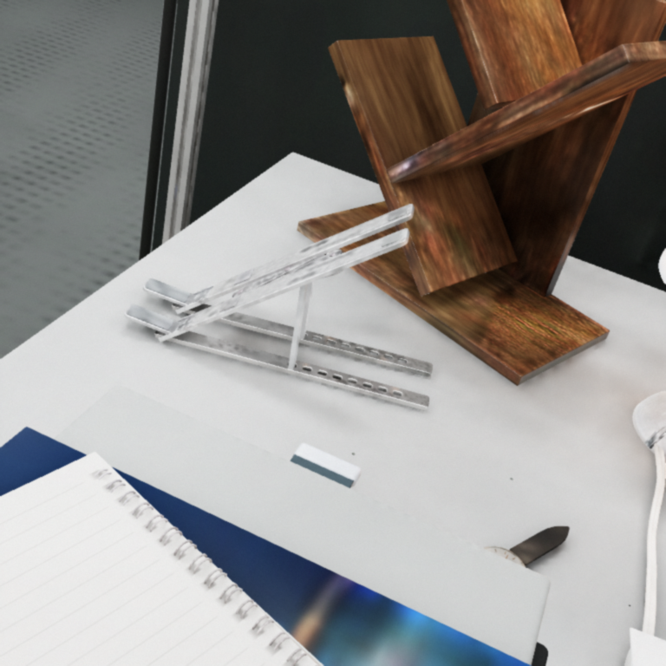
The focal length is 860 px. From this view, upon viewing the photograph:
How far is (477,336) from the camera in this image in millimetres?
784

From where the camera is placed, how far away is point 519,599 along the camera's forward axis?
391 millimetres

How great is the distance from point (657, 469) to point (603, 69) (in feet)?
1.02

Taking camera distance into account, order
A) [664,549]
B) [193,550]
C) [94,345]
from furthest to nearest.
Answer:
1. [94,345]
2. [664,549]
3. [193,550]

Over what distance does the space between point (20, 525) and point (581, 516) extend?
437mm

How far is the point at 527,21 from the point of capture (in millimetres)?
733

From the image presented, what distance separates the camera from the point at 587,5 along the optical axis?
0.77 meters

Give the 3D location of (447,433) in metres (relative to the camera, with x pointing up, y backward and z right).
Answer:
(-0.079, -0.676, 0.091)

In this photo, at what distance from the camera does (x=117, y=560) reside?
1.025ft

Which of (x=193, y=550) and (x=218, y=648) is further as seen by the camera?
(x=193, y=550)

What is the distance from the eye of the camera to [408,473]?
62.7 cm

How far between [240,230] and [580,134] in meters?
0.34

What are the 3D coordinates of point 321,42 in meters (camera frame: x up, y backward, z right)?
(0.385, -1.134, -0.015)

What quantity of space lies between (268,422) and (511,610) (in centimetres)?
29.3

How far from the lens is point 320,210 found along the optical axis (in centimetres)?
95.8

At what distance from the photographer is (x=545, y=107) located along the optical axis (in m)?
0.67

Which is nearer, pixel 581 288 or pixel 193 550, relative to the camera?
pixel 193 550
